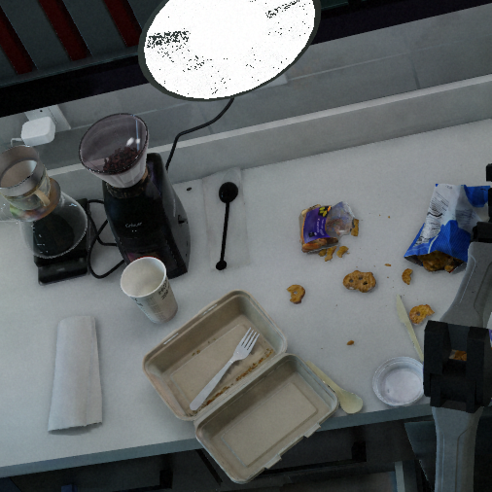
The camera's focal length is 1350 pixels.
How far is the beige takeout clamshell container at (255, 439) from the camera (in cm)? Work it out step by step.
Actual size ≈ 30.4 cm
Edge pixels: (185, 322), (291, 447)
Size in the image = √((291 − 185)² + (447 − 322)²) = 164 px
Depth = focal length × actual size ÷ size in the image = 1350 × 30.4 ÷ 164 = 250.2 cm
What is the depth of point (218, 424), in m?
2.35
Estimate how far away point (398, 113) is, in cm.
256.4
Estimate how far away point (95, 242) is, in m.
2.73
